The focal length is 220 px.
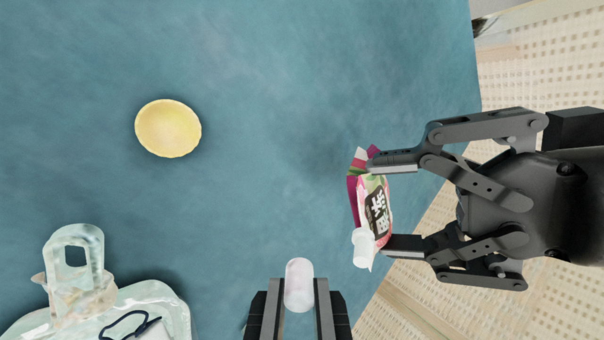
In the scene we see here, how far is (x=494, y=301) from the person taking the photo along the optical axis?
57.8 cm

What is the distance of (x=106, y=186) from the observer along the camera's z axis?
0.184 m

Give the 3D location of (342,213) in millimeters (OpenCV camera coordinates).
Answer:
(64, 68, 353)

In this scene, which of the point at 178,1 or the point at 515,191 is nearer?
the point at 515,191

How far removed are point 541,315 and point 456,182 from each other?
671mm

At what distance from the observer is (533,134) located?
0.137 meters

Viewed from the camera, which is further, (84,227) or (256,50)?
(256,50)

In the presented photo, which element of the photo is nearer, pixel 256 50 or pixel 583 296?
pixel 256 50

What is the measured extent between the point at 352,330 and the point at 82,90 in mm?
870

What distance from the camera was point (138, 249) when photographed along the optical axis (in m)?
0.207

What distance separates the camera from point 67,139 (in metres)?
0.165

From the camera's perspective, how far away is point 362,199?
0.172 meters

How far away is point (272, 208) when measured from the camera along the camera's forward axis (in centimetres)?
27.8

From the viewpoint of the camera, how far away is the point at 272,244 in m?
0.291

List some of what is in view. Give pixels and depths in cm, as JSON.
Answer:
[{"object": "yellow scalloped cup", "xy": [175, 126], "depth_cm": 19.9}, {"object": "drink pouch", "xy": [366, 209], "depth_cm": 17.9}]

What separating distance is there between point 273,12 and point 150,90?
140mm

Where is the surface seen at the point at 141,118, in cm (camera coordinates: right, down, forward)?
(-12.7, -4.1, 17.8)

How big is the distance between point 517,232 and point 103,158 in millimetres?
306
